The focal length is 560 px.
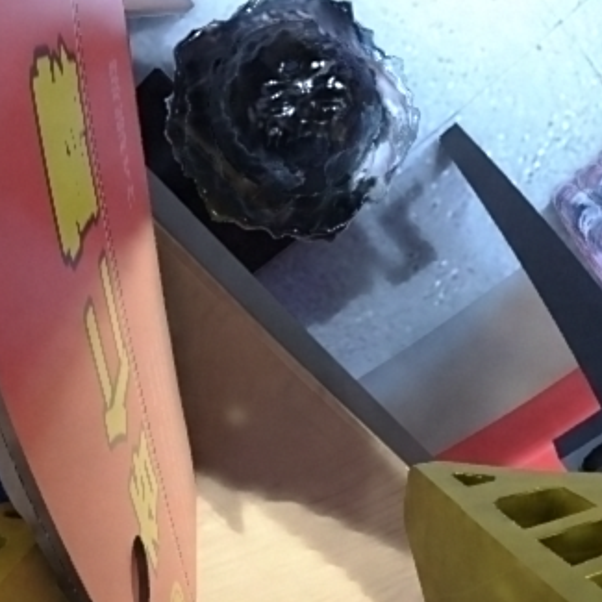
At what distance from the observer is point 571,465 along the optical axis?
206 mm

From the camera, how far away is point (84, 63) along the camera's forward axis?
0.095 meters

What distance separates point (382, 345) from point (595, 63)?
0.644 m

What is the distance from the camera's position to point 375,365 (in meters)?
1.109

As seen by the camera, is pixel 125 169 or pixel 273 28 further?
pixel 273 28

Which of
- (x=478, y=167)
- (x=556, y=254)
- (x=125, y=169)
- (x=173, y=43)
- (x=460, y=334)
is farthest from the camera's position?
(x=460, y=334)

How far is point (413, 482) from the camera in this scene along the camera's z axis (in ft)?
0.295

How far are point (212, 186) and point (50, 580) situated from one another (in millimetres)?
644

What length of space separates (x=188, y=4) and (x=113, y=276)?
805mm

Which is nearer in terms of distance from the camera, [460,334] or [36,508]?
[36,508]

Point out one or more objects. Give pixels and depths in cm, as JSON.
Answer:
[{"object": "black bagged trash bin", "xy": [258, 132], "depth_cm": 84.1}]

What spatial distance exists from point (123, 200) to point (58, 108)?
5.5 centimetres

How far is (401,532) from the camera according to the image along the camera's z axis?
255mm

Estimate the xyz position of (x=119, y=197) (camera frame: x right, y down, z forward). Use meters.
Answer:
(-0.043, -0.024, 0.125)

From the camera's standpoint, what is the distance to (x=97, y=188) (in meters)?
0.102

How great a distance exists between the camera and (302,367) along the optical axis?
8.24 inches

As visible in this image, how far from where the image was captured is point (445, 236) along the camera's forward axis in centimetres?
96.3

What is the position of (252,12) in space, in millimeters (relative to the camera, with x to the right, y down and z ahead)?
(-48, -319, 561)
